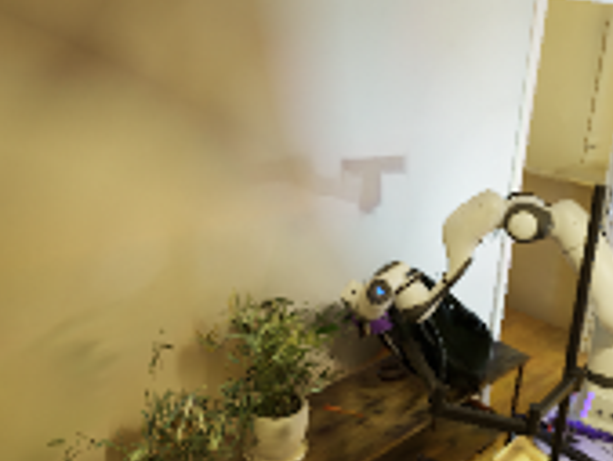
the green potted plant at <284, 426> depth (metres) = 1.72
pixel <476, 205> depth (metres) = 1.65
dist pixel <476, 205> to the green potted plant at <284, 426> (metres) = 0.76
